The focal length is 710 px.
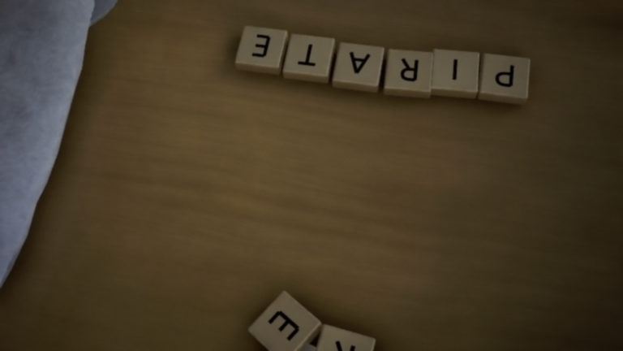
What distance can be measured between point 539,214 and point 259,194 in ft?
0.352

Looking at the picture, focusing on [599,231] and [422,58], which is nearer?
[599,231]

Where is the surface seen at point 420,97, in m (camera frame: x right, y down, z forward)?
(0.044, -0.032, 0.289)

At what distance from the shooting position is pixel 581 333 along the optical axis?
0.249 metres

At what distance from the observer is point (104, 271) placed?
0.881 feet

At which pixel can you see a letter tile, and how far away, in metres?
[357, 72], 0.289 metres

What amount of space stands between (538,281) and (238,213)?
11.4 cm

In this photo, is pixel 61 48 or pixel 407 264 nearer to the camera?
pixel 407 264

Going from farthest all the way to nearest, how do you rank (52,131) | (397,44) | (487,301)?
(397,44), (52,131), (487,301)

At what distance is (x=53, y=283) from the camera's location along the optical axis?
268mm

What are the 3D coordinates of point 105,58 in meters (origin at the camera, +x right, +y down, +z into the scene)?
(-0.089, -0.051, 0.308)

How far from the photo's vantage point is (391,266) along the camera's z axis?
263 millimetres

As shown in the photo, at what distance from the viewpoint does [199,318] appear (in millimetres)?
259

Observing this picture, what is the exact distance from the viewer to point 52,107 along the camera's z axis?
28.0cm

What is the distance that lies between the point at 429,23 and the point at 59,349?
0.197 meters

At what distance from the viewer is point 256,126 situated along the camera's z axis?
0.290m

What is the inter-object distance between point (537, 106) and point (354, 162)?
0.254 feet

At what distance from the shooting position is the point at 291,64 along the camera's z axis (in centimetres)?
29.3
